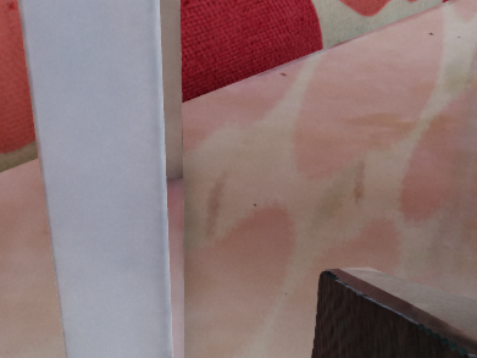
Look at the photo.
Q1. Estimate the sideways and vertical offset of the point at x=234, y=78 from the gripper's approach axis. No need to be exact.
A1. The gripper should go 1 inch right and 2 inches down.

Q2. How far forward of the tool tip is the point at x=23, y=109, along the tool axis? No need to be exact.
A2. About 10 inches.

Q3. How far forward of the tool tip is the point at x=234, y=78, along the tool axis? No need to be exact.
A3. About 14 inches.

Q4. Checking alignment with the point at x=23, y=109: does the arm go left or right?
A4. Left, I think.

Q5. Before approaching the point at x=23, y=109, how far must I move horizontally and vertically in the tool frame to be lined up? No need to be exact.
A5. The alignment correction needed for the point at x=23, y=109 in the gripper's frame is 3 inches left and 2 inches down.

